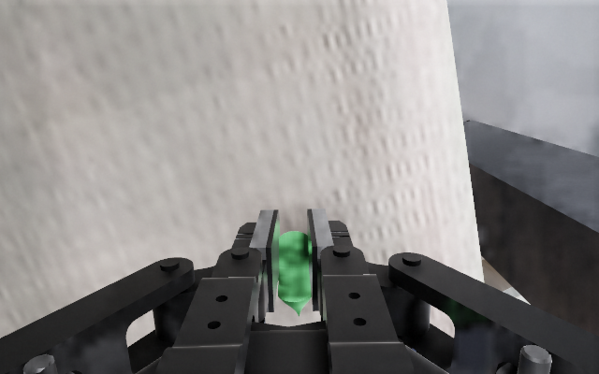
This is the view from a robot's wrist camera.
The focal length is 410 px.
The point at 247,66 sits 6.2 inches from the camera.
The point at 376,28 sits 6.1 inches from the camera.
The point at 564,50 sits 34.6 inches from the camera.
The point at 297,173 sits 6.6 inches from the camera.
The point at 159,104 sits 6.3 inches from the camera.
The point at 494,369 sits 3.4 inches from the camera.
